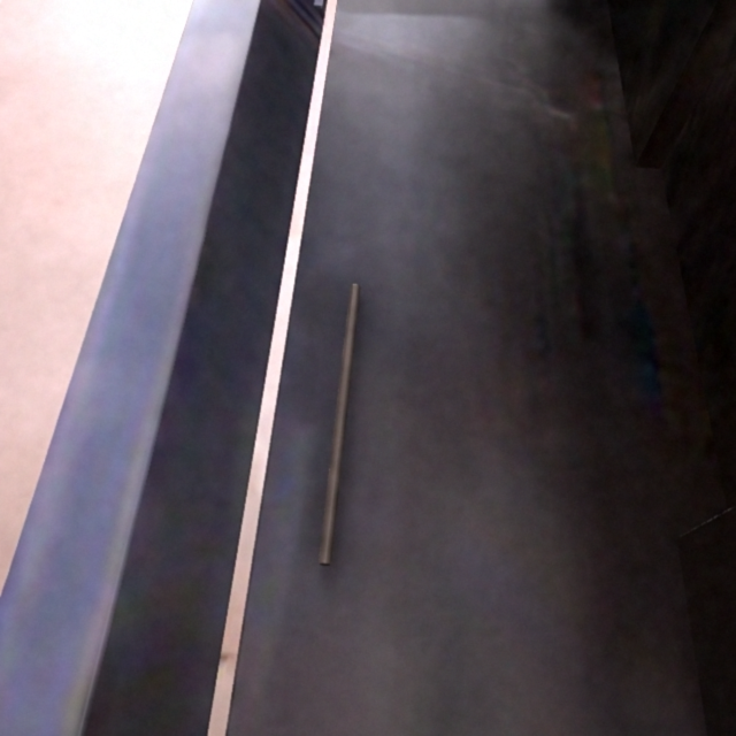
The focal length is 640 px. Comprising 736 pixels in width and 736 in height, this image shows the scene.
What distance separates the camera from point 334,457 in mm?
204

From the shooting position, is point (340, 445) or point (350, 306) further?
point (350, 306)

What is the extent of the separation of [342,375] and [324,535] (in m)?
0.054

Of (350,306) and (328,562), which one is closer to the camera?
(328,562)

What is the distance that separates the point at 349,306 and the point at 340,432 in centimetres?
4.9

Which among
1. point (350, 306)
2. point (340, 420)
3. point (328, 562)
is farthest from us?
point (350, 306)

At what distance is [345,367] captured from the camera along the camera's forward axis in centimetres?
21.9

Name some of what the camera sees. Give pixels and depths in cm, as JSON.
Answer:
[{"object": "thin rod", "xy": [329, 529], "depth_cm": 19.4}]

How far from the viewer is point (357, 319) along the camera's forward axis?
23.0cm

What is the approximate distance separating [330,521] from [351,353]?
0.059 metres

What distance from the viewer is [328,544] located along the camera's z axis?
19.1 cm

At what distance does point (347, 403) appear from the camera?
8.45 inches

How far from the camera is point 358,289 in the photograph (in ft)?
0.772

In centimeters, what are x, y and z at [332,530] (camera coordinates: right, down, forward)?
(-1.1, 4.9, 19.4)

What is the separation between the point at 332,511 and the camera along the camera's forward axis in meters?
0.196

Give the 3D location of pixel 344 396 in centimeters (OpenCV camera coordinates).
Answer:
(-0.8, 0.9, 21.4)

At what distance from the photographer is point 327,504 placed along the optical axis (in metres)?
0.198

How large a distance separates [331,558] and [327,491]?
0.067 ft
